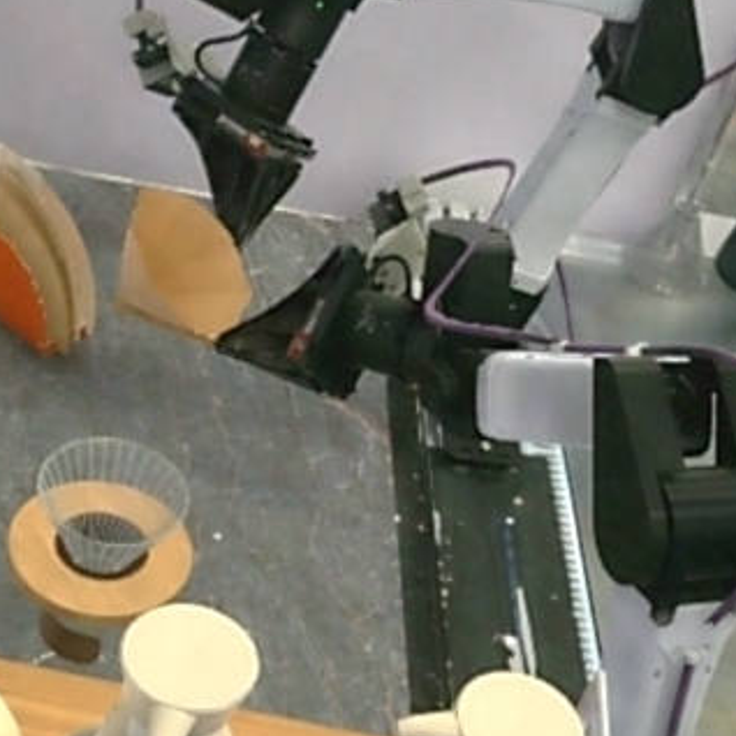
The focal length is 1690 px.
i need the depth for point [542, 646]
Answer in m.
about 1.33 m
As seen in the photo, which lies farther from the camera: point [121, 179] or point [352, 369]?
point [121, 179]
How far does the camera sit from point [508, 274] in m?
about 1.15 m
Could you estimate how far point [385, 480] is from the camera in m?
about 1.44 m
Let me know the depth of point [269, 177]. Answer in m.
about 1.27 m
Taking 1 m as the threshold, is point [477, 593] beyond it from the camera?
yes
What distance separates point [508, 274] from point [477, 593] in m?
about 0.33 m
